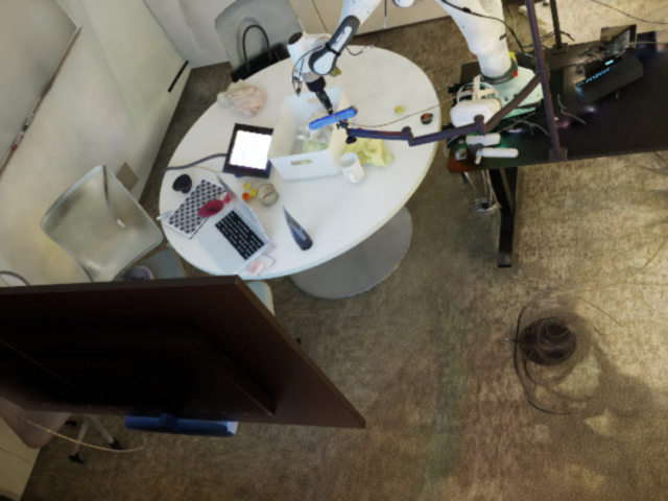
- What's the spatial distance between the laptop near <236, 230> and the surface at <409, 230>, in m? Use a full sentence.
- Between the laptop near <236, 230> and the surface at <409, 230>, the distance is 1.00 meters.
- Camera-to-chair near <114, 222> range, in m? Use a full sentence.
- Relative to the camera, the chair near <114, 222> sits at a depth of 3.27 meters.
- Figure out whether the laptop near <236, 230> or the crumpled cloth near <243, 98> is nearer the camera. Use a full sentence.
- Depth-wise, of the crumpled cloth near <243, 98> and the laptop near <236, 230>, the nearer is the laptop.
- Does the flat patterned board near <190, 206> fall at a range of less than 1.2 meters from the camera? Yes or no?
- No
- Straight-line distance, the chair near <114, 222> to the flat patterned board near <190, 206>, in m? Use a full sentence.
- The chair near <114, 222> and the flat patterned board near <190, 206> are 0.49 meters apart.
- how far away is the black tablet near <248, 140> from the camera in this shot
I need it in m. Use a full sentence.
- Measured from the camera, the black tablet near <248, 140> is 3.05 meters away.
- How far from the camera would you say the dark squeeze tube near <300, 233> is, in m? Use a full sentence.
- The depth at the dark squeeze tube near <300, 233> is 2.54 meters.
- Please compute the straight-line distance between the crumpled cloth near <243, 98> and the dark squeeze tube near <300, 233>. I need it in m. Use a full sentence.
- A straight line from the crumpled cloth near <243, 98> to the dark squeeze tube near <300, 233> would be 1.06 meters long.
